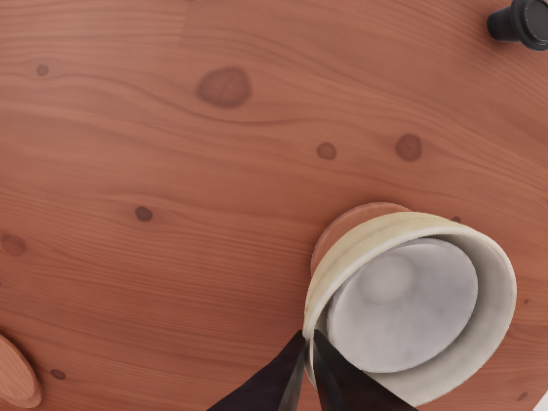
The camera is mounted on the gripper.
Q1. How far is the dark grey container displaced sideways from the gripper fingers?
A1. Right 125 mm.

Q2. How big is the sideways gap from the hand to the wooden coaster located at (8, 373), and which way?
A2. Left 277 mm.

Q3. From the gripper's perspective, how far above or below its aim is the dark grey container?
A3. Up 168 mm.

Q4. If we only count the gripper's forward direction, how far is the dark grey container from the fingertips?
A4. 50 mm.

Q5. Approach-axis distance from fingertips to the wooden coaster located at (8, 373), please.
A5. 22 mm.

